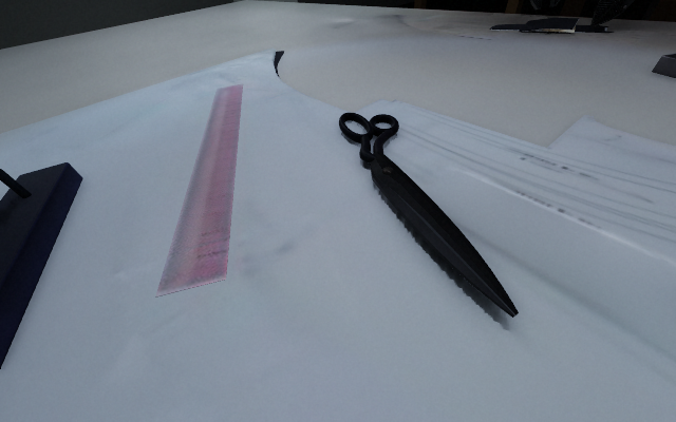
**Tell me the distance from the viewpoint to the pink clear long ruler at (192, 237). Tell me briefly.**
Somewhere near 0.240 m.

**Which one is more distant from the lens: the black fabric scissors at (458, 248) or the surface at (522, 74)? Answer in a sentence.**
The surface at (522, 74) is further away.

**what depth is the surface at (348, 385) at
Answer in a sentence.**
I'd say 0.147 m.

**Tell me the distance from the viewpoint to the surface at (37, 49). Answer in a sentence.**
That's 1.207 m.

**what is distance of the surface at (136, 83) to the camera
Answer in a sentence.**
That's 0.636 m.

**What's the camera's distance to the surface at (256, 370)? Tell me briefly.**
Maybe 0.157 m.

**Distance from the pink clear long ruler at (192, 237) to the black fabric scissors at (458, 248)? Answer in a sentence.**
It's about 0.221 m.

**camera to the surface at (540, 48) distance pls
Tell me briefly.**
0.525 m from the camera.

